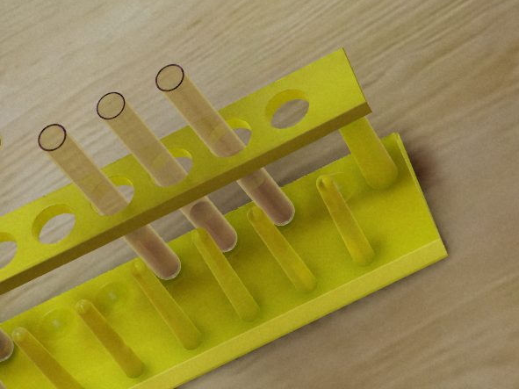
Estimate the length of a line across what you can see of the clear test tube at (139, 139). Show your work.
Actual span ≈ 1.4 cm
Endpoints: (128, 150), (151, 130)
Span in the image = √((151 - 128)² + (150 - 130)²) = 30 px
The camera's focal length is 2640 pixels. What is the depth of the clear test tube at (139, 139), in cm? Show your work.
Depth = focal length × actual span / span in the image = 2640 × 1.4 / 30 = 123.2 cm
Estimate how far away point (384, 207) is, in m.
1.33
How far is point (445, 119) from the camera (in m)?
1.36
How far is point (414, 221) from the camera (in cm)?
132.0
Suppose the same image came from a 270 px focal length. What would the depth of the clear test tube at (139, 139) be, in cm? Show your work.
Depth = focal length × actual span / span in the image = 270 × 1.4 / 30 = 12.6 cm
